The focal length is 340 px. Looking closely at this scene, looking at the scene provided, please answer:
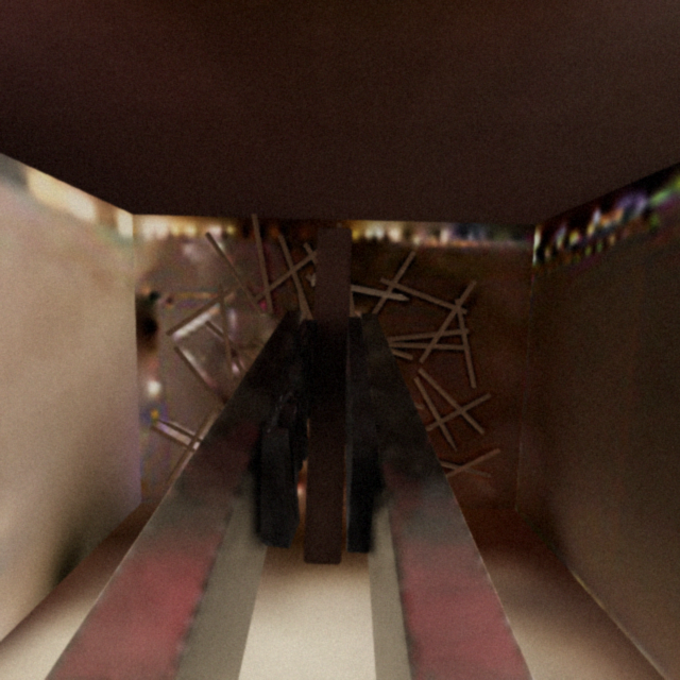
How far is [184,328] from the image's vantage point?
12.5 centimetres

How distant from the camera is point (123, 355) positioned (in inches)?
4.69

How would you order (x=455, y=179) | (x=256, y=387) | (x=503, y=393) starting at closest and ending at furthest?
(x=256, y=387)
(x=455, y=179)
(x=503, y=393)

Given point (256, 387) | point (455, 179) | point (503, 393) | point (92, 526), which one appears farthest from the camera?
point (503, 393)

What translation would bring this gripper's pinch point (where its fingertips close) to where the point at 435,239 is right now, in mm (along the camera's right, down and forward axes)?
(37, -39, 36)

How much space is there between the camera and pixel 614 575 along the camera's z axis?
0.086 m

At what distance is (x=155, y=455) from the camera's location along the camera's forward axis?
130 mm

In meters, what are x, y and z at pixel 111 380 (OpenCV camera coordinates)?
(-0.077, 0.014, 0.113)

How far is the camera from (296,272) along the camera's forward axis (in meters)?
0.124

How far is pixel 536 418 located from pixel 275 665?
0.106m

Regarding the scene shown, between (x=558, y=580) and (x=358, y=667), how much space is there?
64 mm

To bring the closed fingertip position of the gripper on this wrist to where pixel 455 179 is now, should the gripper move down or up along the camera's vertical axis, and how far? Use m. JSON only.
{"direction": "up", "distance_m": 0.042}

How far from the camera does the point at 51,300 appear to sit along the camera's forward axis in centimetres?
8.9

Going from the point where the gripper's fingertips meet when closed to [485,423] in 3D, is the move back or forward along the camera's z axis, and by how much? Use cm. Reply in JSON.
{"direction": "forward", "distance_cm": 4.3}

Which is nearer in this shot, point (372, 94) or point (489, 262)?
point (372, 94)

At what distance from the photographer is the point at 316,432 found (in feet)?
0.269

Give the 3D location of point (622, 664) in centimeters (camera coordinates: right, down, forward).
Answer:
(6.2, 7.2, 7.4)

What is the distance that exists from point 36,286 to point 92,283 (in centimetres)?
2.0

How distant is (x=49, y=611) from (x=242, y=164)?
11.9 cm

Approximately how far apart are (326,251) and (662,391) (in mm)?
83

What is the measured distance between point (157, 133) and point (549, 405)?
0.131 m

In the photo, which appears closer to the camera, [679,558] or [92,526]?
[679,558]

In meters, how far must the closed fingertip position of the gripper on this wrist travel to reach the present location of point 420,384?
0.051

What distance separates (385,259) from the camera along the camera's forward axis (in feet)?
0.405

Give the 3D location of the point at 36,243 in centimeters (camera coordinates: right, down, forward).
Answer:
(-7.6, -2.4, 8.4)

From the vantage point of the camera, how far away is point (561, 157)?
0.070m

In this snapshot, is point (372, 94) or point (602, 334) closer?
point (372, 94)
